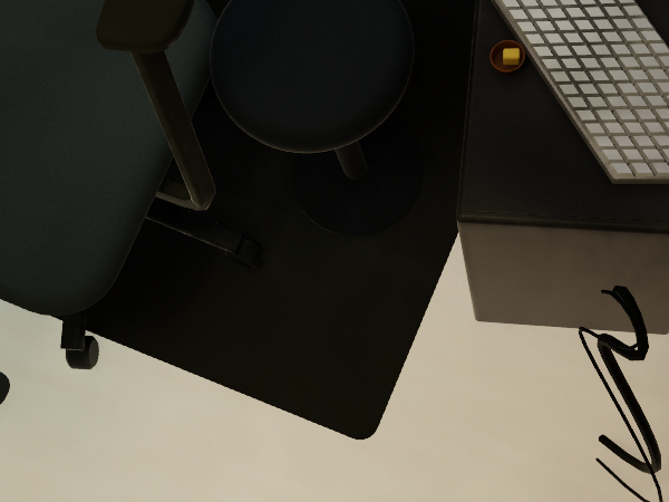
### Which of the two, the surface at 232,5 or the keyboard at 663,140, is further from the camera?
the surface at 232,5

### Does the gap between the lens and the surface at 416,37 exceed 1 m? Return a boolean.
true

### Can you tell how far the surface at 267,69 is from the camera?
1.54 m

